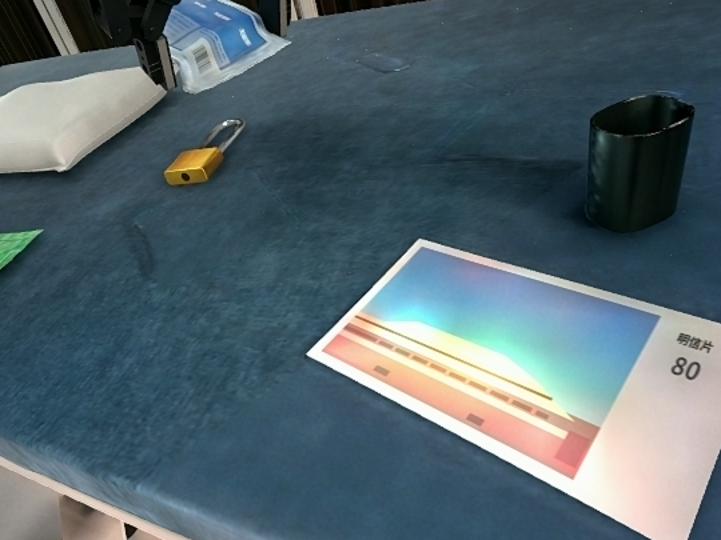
In camera coordinates, the black cylinder located at (653, 164) has a depth of 0.24 m.
The image puts the yellow padlock located at (198, 166) at a depth of 0.39 m.
The spot at pixel (267, 80) is at a depth of 0.55 m.
As far as I can tell, the card located at (588, 412) is 0.20 m from the camera.
Along the optical axis, the white bag located at (58, 134) is offset behind the spot at pixel (422, 154) by 0.10 m.
